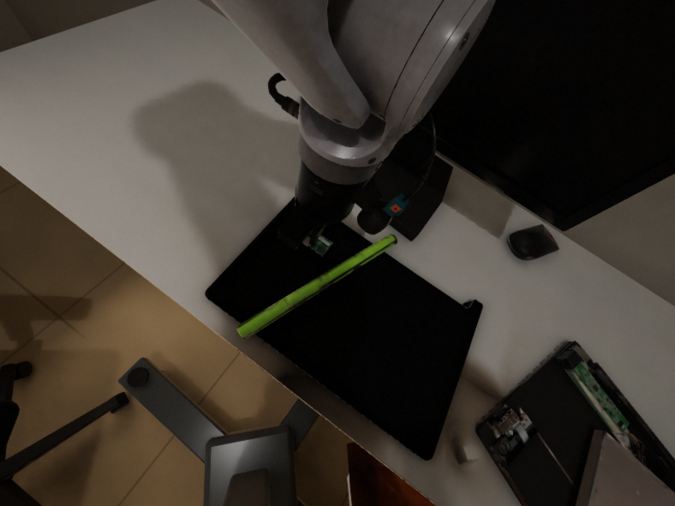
closer: the black computer mouse at (523, 241) or the green battery pack at (306, 289) - the green battery pack
pixel (111, 264) distance from lens - 100.9 cm
Euclidean pixel (59, 276)–the black computer mouse at (523, 241) - 147.5 cm
Euclidean pixel (111, 264)–the green battery pack at (306, 289) - 110.1 cm
farther one between pixel (439, 0) and pixel (194, 380) - pixel (194, 380)
pixel (391, 136)/pixel (59, 276) closer to camera - pixel (391, 136)
